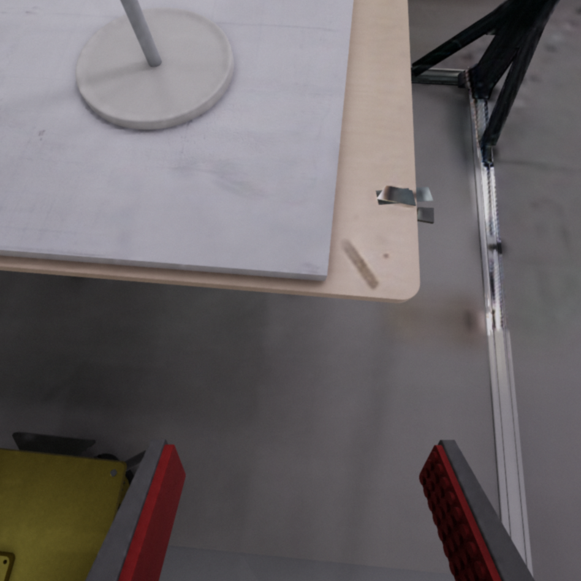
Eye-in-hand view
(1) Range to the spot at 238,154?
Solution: Around 14.4 in.
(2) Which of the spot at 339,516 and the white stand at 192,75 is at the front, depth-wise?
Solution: The white stand at 192,75.
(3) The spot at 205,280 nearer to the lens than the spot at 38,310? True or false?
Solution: True.
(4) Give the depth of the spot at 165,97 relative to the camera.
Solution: Around 14.8 in.
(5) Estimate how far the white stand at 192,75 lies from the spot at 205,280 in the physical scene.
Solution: Around 10.9 in.
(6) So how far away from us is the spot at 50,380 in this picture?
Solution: Around 34.8 in.
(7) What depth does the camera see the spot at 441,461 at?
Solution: Around 3.7 in.
